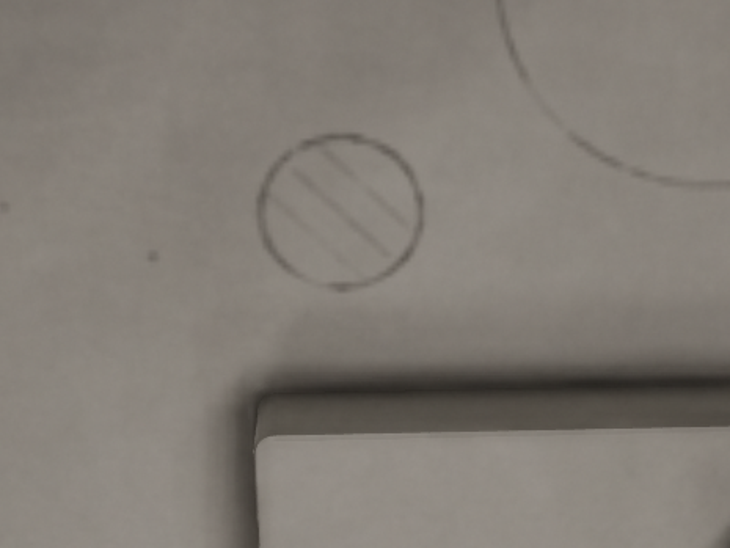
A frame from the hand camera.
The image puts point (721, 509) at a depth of 21.0 centimeters.
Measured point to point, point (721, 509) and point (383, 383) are 5.1 centimeters apart.
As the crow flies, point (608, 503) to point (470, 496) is 2.0 centimeters.
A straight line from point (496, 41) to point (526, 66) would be 0.5 centimeters long.
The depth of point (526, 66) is 19.9 centimeters.
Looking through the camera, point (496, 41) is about 19.8 centimeters away.
